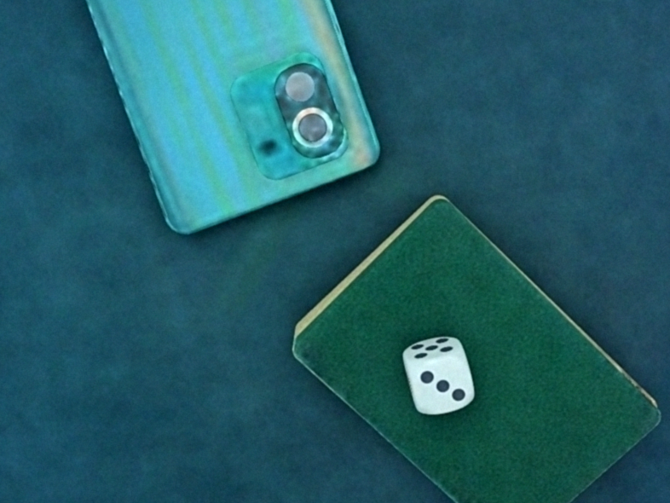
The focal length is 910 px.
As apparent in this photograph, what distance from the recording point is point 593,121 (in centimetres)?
29.5

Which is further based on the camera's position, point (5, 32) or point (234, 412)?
point (234, 412)

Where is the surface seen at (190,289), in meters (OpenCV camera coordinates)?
(-0.048, 0.013, 0.301)

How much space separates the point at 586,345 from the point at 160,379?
5.50 inches

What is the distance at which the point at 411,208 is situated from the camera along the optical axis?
299mm

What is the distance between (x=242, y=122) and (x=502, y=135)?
84 mm

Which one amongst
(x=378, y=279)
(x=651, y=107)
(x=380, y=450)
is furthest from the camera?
(x=380, y=450)

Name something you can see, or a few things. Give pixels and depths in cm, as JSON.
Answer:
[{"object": "green sponge", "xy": [488, 449], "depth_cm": 28.9}, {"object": "white die", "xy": [447, 384], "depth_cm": 26.5}]

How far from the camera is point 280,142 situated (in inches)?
11.09

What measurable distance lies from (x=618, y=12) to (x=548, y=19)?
2.2 centimetres

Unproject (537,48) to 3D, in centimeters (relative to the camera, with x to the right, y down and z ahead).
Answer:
(6.4, -6.4, 28.8)

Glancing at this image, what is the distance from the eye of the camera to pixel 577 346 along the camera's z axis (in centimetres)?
28.3

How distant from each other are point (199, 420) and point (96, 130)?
10.4 cm

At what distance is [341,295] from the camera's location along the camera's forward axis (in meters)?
0.278

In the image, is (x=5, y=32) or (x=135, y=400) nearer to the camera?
(x=5, y=32)

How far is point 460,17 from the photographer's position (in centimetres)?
28.5

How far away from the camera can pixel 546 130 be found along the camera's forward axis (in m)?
0.295

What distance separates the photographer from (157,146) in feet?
0.922
